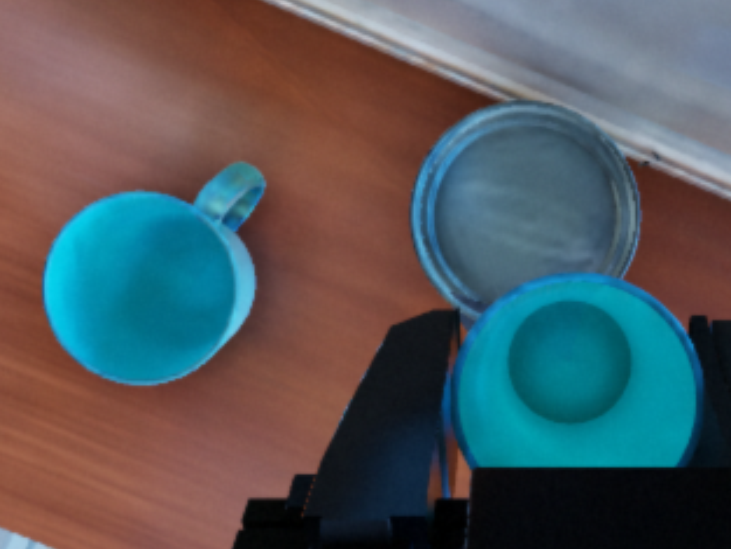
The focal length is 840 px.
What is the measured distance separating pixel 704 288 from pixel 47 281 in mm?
208

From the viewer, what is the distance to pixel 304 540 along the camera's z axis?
0.120m

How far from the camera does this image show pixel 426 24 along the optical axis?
0.806ft

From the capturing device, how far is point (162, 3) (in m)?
0.305

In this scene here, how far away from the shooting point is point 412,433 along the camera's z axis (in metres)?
0.122

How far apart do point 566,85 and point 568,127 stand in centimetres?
1.6

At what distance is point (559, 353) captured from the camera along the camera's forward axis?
7.16 inches

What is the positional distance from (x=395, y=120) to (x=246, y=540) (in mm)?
196

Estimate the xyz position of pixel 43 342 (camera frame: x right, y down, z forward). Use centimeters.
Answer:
(-10.6, 2.3, 31.6)

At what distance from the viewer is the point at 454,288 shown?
240 mm

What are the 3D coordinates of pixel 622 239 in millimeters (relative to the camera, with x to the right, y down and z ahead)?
(74, -10, 232)

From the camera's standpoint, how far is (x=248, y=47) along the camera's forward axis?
0.987 ft

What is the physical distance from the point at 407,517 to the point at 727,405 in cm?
5.1

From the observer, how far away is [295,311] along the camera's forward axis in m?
0.303

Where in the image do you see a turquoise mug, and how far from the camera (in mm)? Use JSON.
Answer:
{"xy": [164, 265], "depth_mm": 306}

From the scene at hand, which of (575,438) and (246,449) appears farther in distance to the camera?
(246,449)
